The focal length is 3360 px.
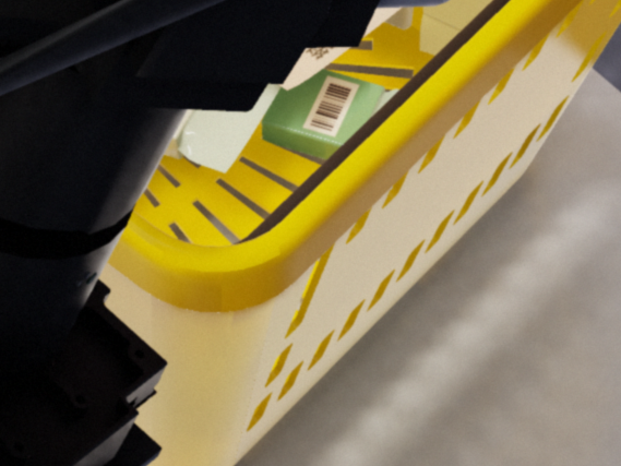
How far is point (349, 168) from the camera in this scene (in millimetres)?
922

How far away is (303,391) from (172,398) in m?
0.117

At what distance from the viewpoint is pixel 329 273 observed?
998mm

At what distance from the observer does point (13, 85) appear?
0.648 metres

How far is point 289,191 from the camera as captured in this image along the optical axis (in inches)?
46.32

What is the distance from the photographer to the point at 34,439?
75.8 centimetres

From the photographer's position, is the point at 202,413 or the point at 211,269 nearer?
the point at 211,269

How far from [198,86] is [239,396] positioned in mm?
376

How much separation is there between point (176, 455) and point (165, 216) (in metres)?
0.109

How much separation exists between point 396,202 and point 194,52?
364 mm

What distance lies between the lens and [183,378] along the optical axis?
1.003 m

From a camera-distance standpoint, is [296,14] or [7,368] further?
[7,368]

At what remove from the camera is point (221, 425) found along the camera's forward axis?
3.474ft

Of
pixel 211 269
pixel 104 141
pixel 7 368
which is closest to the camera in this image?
pixel 104 141

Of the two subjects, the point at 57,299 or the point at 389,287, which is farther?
the point at 389,287

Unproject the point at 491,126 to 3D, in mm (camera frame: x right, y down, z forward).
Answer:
(57, -33, 1052)

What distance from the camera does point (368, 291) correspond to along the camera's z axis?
1.093 m

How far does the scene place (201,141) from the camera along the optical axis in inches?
45.59

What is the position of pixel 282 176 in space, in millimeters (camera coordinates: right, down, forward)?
(-10, -20, 1181)

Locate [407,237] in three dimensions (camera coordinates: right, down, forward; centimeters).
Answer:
(3.1, 0.1, 107.7)

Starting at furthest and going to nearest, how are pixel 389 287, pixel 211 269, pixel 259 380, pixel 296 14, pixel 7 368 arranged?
pixel 389 287, pixel 259 380, pixel 211 269, pixel 7 368, pixel 296 14

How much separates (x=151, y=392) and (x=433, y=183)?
0.876 feet

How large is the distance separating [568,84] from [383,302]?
9.7 centimetres
